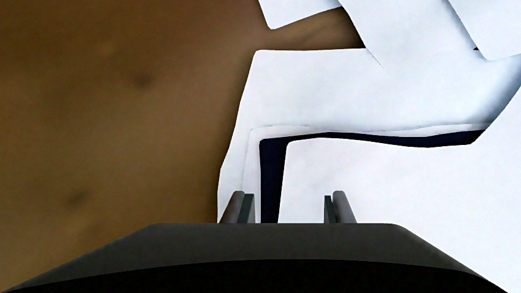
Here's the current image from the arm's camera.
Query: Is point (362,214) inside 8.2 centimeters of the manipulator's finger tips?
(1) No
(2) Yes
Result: (2)
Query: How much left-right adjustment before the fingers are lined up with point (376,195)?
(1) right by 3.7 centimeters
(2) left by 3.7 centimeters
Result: (1)
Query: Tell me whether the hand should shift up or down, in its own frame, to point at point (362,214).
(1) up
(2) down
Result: (2)
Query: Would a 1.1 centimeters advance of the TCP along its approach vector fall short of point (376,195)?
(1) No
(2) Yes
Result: (2)
